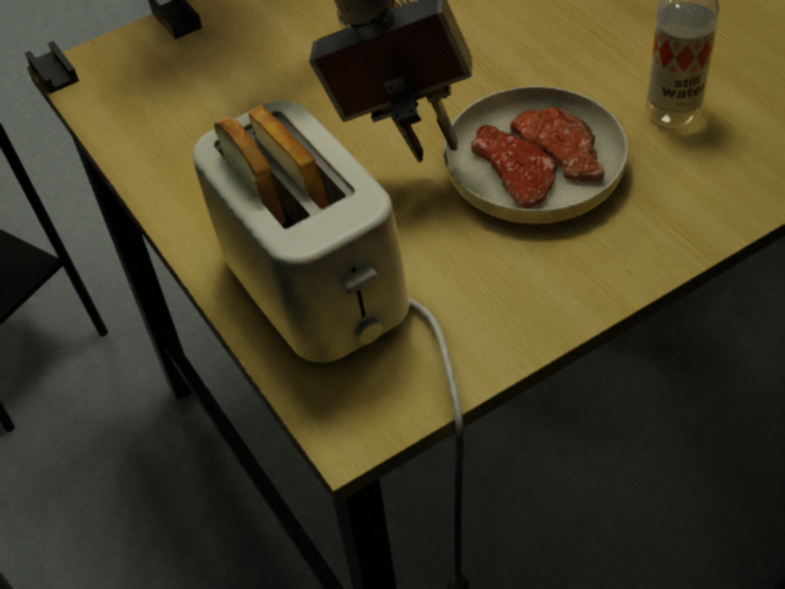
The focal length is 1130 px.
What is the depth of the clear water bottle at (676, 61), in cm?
124.5
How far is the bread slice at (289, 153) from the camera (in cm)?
116.1
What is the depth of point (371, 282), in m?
1.057
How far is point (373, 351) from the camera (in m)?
1.151
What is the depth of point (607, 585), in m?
1.749
